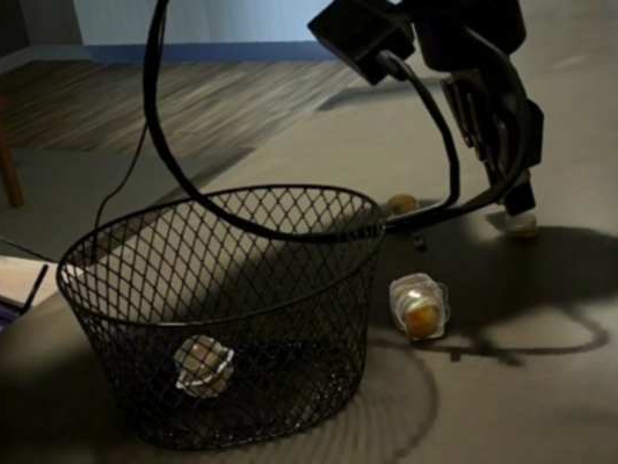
Between the point at [501, 220] and the clear plastic package at [426, 303], what's the distance? [millimetres] Use a full sentence.
In the real scene, the point at [501, 220] and the clear plastic package at [426, 303] are separated by 189 millimetres, point to point.
How far is the small rounded food at [529, 219] from the round tan disc at [402, 207]? [millimetres] Use a full sentence.
The vector from the small rounded food at [529, 219] to the round tan disc at [402, 207] has a length of 102 millimetres.
From the viewpoint of this shot, is the black wire mesh bowl at [375, 249] under 200 millimetres away?
No.
Is the clear plastic package at [426, 303] farther from the camera than the round tan disc at [402, 207], or is it the other way around? Use a full sentence.
Checking the clear plastic package at [426, 303] against the round tan disc at [402, 207], the farther from the camera turns out to be the round tan disc.
Please report the distance between the lens and the small rounded food at [529, 219]. [millimetres] Use a full sentence.
The image puts the small rounded food at [529, 219] at a depth of 767 millimetres.
From the camera, how far is the point at [97, 414]? [millimetres] Use a full sentence.
From the lens, the point at [97, 414] is about 629 millimetres away.
